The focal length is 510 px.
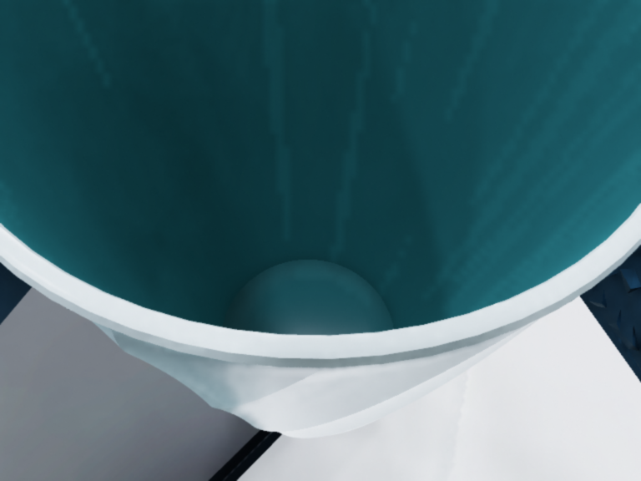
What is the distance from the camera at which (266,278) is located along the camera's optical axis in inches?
6.80

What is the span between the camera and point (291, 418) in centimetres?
7.5

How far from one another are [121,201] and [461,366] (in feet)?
0.231

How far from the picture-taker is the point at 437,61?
0.101 metres

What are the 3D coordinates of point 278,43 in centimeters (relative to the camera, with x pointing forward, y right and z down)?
(10.7, -0.9, -4.2)

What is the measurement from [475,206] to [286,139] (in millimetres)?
51

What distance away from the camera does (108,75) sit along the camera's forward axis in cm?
8.7

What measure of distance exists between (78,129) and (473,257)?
80mm

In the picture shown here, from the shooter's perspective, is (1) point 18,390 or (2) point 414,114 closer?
(2) point 414,114

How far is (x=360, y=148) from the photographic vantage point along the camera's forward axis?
0.131m

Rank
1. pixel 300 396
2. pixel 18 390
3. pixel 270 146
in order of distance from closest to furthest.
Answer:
1. pixel 300 396
2. pixel 270 146
3. pixel 18 390

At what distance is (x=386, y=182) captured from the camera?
5.31 inches

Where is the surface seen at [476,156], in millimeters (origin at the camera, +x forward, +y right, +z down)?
(104, 32, -17)

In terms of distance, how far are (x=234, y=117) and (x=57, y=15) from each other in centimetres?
4.9

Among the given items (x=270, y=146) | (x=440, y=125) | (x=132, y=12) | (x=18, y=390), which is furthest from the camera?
(x=18, y=390)

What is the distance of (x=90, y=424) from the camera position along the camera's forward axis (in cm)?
19.1

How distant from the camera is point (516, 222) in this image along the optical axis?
90 mm

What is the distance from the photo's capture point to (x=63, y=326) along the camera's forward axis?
210 mm

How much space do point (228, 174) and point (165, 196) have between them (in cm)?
2.1

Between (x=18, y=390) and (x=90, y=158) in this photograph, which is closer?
(x=90, y=158)

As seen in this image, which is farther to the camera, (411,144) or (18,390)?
(18,390)

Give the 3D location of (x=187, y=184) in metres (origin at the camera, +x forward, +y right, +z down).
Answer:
(0.121, -0.032, -0.014)

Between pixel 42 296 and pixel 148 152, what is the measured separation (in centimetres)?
14.5
